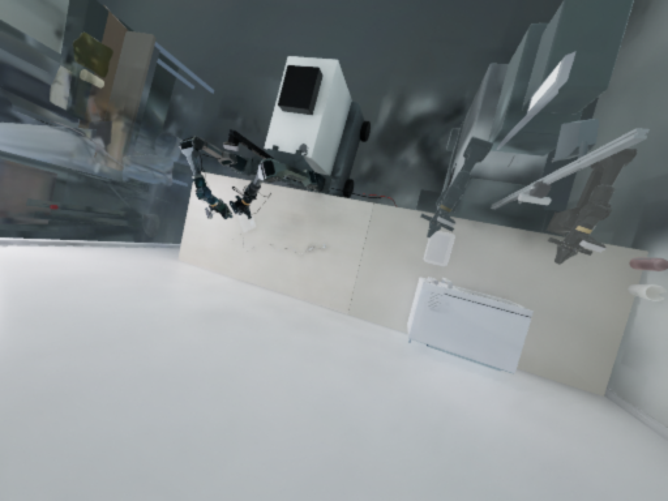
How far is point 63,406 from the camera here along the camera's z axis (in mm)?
468

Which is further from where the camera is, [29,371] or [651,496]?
[651,496]

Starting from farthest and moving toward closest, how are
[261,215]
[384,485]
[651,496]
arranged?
1. [261,215]
2. [651,496]
3. [384,485]

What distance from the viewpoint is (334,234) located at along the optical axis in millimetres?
1470

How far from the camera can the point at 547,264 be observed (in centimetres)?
115.7

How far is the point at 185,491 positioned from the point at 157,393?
253 mm

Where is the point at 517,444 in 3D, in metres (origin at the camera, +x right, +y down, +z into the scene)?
(0.510, 0.539, 0.652)

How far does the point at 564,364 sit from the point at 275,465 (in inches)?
55.64

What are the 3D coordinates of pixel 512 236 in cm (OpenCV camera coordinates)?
(91.1, -7.0, 120.0)

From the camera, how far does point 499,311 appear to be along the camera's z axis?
99.7 centimetres

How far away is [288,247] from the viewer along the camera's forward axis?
61.41 inches

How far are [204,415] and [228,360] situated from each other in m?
0.216

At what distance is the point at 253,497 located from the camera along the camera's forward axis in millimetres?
388

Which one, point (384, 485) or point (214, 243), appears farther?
point (214, 243)

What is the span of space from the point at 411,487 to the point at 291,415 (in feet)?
0.943

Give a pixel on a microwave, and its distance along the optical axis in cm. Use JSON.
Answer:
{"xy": [463, 326], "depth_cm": 103.4}

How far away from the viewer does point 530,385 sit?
3.396ft

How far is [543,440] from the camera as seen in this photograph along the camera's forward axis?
0.693 m
